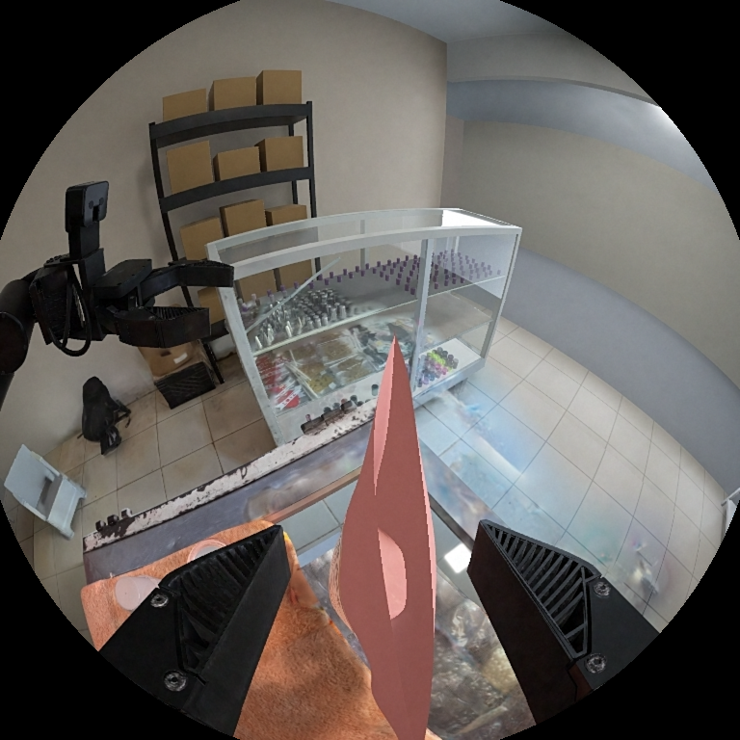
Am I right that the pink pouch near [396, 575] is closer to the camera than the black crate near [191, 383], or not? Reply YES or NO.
YES
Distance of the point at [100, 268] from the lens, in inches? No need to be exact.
7
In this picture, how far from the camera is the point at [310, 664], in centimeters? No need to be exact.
12
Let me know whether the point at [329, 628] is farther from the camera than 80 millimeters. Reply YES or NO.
YES
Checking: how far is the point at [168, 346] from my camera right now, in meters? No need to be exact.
0.18
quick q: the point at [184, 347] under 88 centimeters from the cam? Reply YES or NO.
NO
